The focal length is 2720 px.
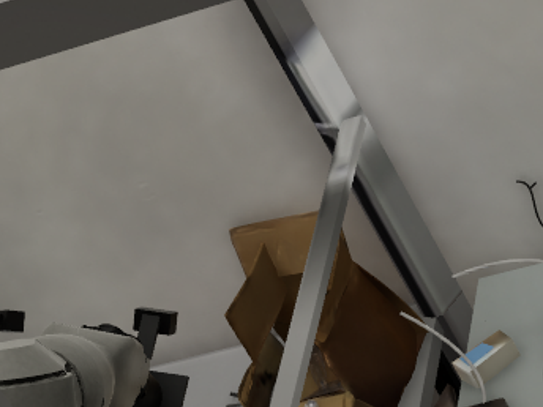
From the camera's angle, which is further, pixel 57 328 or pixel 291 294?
pixel 291 294

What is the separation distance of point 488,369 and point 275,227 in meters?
0.31

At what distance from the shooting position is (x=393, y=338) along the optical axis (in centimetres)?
307.5

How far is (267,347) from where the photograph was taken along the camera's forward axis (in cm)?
318.4

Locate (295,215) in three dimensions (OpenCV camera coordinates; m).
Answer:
(0.028, 0.014, 3.105)

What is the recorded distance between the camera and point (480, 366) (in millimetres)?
2993

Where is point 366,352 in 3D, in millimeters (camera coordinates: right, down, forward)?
(107, 167, 3036)

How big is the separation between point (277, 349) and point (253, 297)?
14.0cm

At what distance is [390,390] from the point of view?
10.030ft

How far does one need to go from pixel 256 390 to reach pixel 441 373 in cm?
22.4

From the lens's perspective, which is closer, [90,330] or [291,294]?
[90,330]

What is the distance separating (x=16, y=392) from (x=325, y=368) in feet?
2.89

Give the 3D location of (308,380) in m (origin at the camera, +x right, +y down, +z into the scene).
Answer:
(0.043, 0.207, 3.162)

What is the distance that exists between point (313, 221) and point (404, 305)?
5.65 inches

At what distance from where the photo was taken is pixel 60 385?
7.731 feet

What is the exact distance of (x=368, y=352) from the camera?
303.8cm

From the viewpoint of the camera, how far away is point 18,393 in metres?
2.33

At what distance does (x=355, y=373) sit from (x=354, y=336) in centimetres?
4.0

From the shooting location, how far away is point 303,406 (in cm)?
304.4

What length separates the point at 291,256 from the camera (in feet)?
10.23
